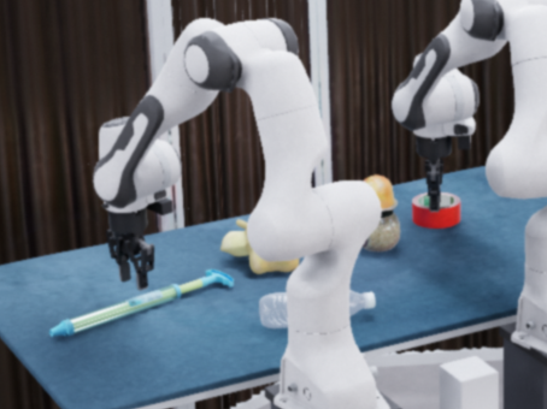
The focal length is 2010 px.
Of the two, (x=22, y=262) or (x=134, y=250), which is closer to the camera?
(x=134, y=250)

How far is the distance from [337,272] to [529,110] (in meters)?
0.49

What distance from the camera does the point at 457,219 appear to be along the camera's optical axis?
14.369ft

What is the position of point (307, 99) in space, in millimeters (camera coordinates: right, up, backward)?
(59, 181, -3462)

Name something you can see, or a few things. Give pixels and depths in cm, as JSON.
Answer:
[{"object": "blue yellow toy", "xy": [141, 300], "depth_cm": 400.8}]

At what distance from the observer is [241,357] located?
3.80 meters

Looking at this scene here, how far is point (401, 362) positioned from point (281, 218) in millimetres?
1801

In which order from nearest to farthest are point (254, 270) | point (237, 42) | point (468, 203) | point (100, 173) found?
point (237, 42), point (100, 173), point (254, 270), point (468, 203)

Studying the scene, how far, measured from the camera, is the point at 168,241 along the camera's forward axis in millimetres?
4365

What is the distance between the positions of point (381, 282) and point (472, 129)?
402 millimetres

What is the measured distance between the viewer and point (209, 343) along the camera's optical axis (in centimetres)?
386.6

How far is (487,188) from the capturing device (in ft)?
15.02

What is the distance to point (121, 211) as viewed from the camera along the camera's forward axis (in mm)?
3905

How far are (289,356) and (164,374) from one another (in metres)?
0.30

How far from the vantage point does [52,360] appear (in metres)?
3.83

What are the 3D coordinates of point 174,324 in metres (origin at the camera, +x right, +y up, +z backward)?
(-0.195, -0.236, -3.956)

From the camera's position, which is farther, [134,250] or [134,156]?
[134,250]

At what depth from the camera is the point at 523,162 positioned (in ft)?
11.97
